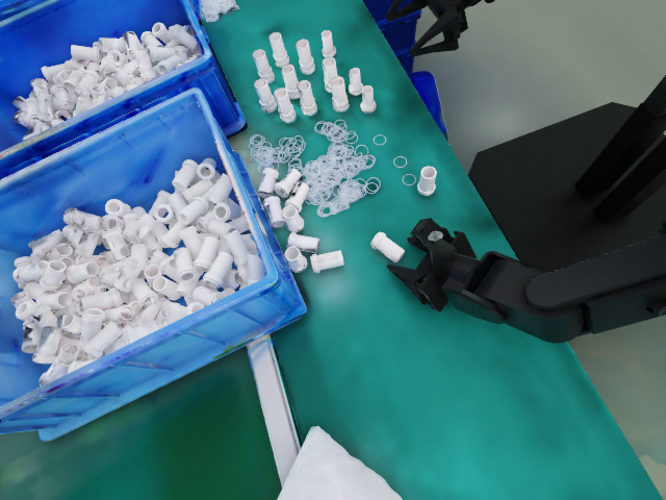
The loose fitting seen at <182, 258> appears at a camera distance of 608 mm.
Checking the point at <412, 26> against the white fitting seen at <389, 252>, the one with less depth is the white fitting seen at <389, 252>.
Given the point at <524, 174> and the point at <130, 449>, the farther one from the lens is the point at <524, 174>.
